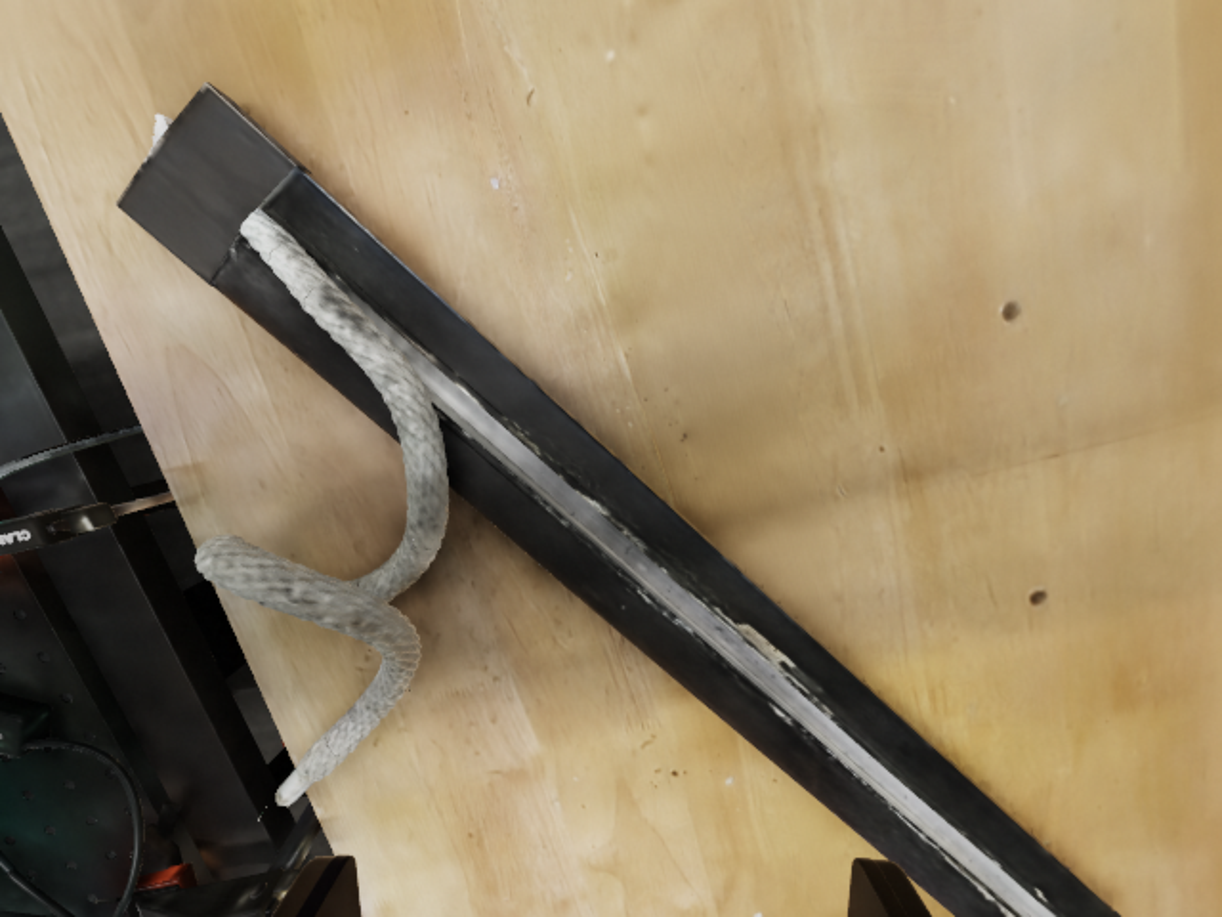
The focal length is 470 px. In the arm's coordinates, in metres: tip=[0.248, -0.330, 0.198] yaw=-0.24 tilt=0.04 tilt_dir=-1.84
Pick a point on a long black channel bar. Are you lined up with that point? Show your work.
Long black channel bar: at (585, 518)
Going straight down, the gripper lands at: (607, 557)
Gap right in the picture ~ -0.012 m
Gap up in the picture ~ 0.017 m
Picture right, in the arm's axes = (cos(yaw), sin(yaw)) = (cos(-0.24), sin(-0.24)) = (0.971, -0.238)
Picture up, in the arm's axes = (-sin(yaw), cos(yaw)) = (0.238, 0.971)
Move = gap right * picture right + gap up * picture up = -0.012 * (0.971, -0.238) + 0.017 * (0.238, 0.971) = (-0.008, 0.019) m
New position = tip + move = (0.248, -0.330) + (-0.008, 0.019) = (0.240, -0.311) m
Length of the move = sqrt((-0.008)**2 + 0.019**2) = 0.021 m
Lined up (within 0.02 m)? 0.021 >= 0.02, so no
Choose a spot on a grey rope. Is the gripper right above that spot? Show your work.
Grey rope: at (340, 602)
Going straight down, the gripper lands at: (607, 557)
Gap right in the picture ~ -0.105 m
Gap up in the picture ~ 0.003 m
Picture right, in the arm's axes = (cos(yaw), sin(yaw)) = (cos(-0.24), sin(-0.24)) = (0.971, -0.238)
Picture up, in the arm's axes = (-sin(yaw), cos(yaw)) = (0.238, 0.971)
Move = gap right * picture right + gap up * picture up = -0.105 * (0.971, -0.238) + 0.003 * (0.238, 0.971) = (-0.101, 0.028) m
New position = tip + move = (0.248, -0.330) + (-0.101, 0.028) = (0.147, -0.302) m
Length of the move = sqrt((-0.101)**2 + 0.028**2) = 0.105 m
Lined up (within 0.02 m)? 0.105 >= 0.02, so no
